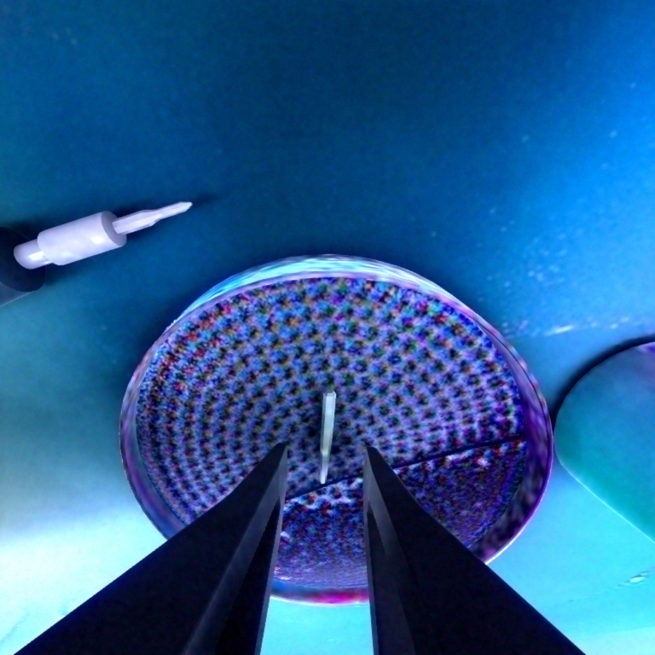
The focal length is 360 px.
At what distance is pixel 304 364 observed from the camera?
0.106 meters

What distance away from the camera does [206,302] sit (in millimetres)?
89

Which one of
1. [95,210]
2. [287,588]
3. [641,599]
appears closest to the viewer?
[95,210]

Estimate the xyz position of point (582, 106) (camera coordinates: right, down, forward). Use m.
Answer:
(0.064, -0.055, 0.090)

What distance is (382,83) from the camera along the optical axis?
0.089 meters

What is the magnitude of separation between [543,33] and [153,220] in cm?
10.3

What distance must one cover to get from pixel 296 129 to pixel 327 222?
25 millimetres

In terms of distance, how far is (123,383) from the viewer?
0.125 m

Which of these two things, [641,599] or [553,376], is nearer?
[553,376]

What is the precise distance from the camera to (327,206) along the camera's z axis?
0.331ft

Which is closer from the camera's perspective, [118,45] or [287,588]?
[118,45]

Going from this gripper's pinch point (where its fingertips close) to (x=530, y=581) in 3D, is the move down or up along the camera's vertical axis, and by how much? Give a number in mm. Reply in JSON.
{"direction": "down", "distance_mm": 71}

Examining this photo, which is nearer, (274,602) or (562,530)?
(562,530)

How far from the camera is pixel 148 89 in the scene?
91mm

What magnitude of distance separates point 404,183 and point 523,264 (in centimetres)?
4.3

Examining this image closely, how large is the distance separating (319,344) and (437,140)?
0.063 meters

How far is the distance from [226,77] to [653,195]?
11.7cm

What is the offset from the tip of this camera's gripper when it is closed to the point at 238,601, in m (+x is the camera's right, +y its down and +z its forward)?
(-0.020, 0.022, -0.028)

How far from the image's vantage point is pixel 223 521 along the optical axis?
0.066m

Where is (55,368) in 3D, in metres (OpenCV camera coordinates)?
(-0.094, 0.014, 0.124)

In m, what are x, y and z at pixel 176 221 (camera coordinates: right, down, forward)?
(-0.044, -0.031, 0.104)

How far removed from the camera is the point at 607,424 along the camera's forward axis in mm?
104

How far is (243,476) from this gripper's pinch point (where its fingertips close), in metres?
0.032

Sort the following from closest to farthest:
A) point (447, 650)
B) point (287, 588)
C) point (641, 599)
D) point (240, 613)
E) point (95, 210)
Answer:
point (447, 650)
point (240, 613)
point (95, 210)
point (287, 588)
point (641, 599)

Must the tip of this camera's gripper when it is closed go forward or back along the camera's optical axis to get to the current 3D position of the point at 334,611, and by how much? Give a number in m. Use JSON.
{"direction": "forward", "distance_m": 0.061}

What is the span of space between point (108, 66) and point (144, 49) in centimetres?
1.0

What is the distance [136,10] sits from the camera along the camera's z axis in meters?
0.085
